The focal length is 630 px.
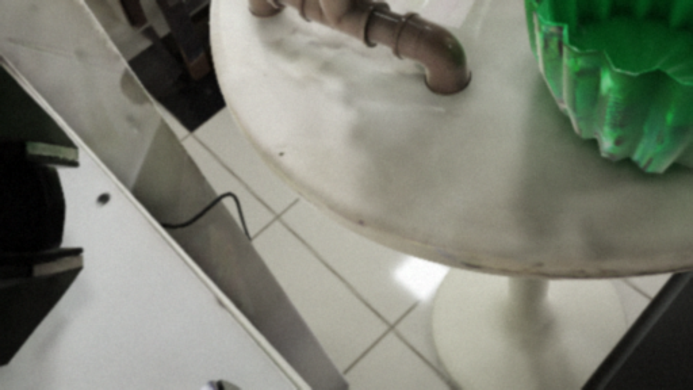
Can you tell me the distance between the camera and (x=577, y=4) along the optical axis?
447 millimetres

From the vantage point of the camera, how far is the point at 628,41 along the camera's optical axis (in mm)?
438

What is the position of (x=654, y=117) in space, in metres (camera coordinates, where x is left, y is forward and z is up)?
(-0.162, 0.333, 0.041)

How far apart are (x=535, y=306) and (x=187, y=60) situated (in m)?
1.183

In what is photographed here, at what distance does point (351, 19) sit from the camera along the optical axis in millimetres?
459

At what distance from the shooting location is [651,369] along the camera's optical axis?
93.7cm

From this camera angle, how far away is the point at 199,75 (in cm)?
184.2

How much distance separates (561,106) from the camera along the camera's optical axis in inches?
16.06

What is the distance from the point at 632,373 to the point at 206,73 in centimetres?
138.7

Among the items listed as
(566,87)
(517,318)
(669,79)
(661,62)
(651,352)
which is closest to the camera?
(669,79)

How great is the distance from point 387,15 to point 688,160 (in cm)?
21.7

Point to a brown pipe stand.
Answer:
[412, 45]

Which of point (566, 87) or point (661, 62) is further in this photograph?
point (661, 62)

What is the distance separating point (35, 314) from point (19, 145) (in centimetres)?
3.6

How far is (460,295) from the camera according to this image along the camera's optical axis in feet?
4.248

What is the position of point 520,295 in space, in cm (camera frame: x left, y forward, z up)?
(-29.7, 108.3, -17.2)

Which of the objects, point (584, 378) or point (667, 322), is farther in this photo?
point (584, 378)

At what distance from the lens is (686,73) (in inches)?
16.31
